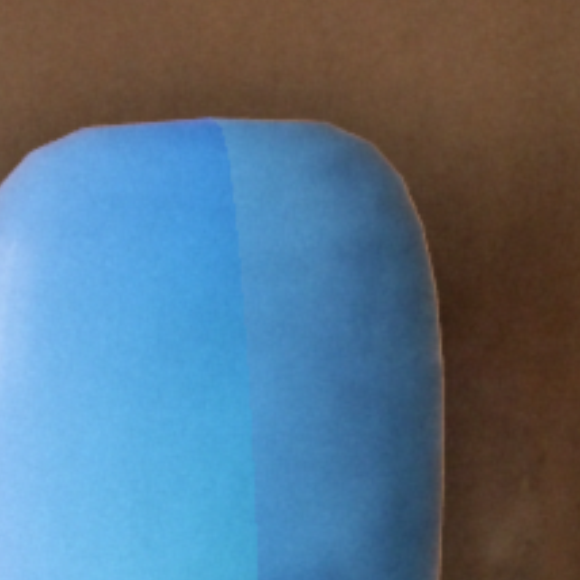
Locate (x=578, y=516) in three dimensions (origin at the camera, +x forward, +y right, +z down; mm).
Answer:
(131, 44, 35)

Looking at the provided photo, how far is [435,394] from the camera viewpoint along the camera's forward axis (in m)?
0.088

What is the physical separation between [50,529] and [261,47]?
0.058 meters

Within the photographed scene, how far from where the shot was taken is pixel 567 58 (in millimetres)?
115

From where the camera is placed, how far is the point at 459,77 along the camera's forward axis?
112mm

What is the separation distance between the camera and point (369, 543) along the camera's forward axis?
0.278ft

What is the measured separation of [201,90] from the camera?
4.11 inches

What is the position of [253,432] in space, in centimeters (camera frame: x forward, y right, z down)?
(7.8, -0.3, 1.3)

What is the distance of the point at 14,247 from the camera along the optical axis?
75 mm

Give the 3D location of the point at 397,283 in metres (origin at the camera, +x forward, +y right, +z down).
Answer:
(0.083, 0.010, 0.000)

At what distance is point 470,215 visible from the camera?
0.116 m

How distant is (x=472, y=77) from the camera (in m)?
0.113

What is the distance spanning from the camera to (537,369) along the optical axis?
0.406 ft
